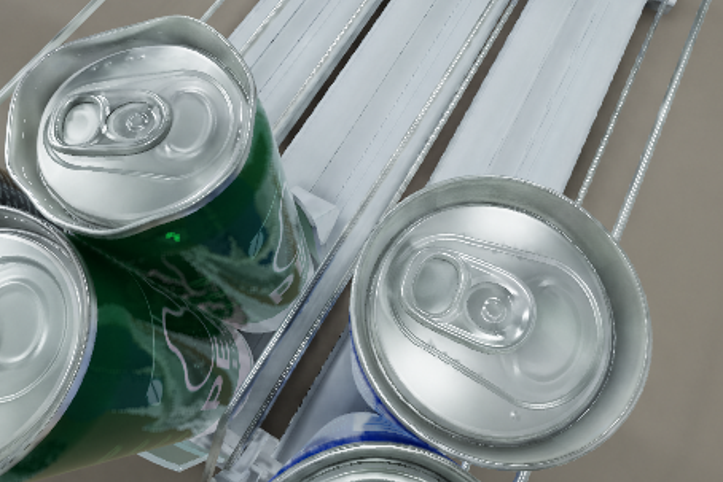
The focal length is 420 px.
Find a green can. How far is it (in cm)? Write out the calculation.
Position in the image: (132, 126)
Endpoints: (118, 260), (238, 51)
Size in the image = √((238 − 118)² + (260 − 51)²) = 241 px
True size ≈ 5.1 cm
Distance from the camera = focal length × true size ÷ size in the image = 420 × 5.1 ÷ 241 = 8.9 cm
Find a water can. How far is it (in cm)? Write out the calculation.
Position in the image: (483, 266)
Endpoints: (349, 322), (651, 322)
Size in the image = 651 − 349 = 302 px
True size ≈ 5.2 cm
Distance from the camera = focal length × true size ÷ size in the image = 420 × 5.2 ÷ 302 = 7.2 cm
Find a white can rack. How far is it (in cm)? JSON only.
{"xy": [368, 99], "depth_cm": 24.6}
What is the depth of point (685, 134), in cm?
24.9
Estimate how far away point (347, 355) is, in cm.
19.9
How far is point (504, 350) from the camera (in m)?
0.072
